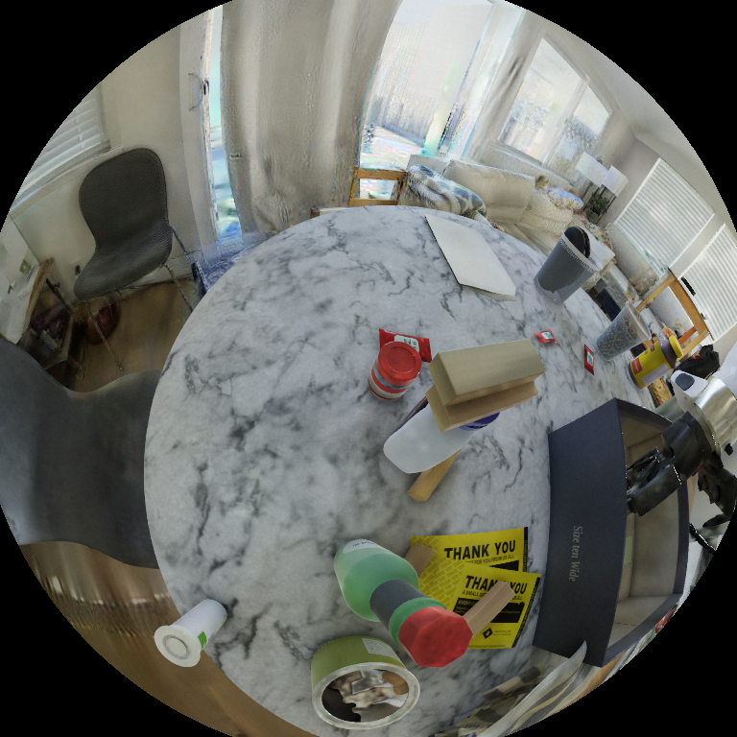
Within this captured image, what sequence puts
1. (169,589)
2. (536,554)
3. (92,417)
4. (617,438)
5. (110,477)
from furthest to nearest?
1. (92,417)
2. (110,477)
3. (536,554)
4. (617,438)
5. (169,589)

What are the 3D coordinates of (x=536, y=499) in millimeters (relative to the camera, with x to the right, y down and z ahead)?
(211, 164, 266)

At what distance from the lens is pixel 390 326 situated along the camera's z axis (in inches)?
13.66

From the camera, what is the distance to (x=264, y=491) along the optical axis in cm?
22.1

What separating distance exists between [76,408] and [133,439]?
23.2 cm

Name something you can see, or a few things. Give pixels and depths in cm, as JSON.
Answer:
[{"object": "yellow thank you mailer", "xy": [485, 545], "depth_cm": 22.9}, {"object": "light brown block", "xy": [507, 357], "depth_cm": 14.0}, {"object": "wooden block", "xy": [496, 404], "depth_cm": 14.1}, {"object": "yellow bottle", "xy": [655, 358], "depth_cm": 37.5}, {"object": "chair", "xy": [123, 209], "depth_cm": 67.8}]

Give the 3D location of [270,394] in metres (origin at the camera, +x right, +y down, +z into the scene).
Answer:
(-0.103, 0.028, 0.269)

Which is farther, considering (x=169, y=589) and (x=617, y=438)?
(x=617, y=438)

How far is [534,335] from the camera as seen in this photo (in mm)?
411

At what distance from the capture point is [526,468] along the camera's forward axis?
28.5 cm

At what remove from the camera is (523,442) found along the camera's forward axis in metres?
0.303

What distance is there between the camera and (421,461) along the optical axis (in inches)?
7.66

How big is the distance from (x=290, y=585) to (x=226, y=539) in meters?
0.071

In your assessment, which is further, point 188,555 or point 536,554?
point 536,554

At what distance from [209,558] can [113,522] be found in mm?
489

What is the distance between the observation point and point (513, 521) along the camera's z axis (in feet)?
0.815

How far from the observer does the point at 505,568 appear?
0.217m

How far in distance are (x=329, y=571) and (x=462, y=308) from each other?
0.388 meters
